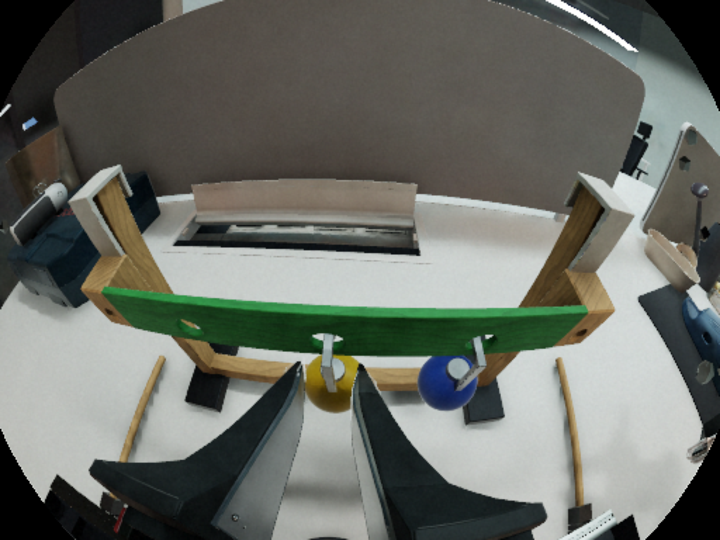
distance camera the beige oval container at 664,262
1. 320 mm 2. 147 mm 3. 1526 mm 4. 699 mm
1
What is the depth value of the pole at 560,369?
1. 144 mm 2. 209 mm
2
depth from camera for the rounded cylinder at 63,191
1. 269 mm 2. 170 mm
1
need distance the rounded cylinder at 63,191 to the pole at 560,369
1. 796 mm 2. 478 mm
1
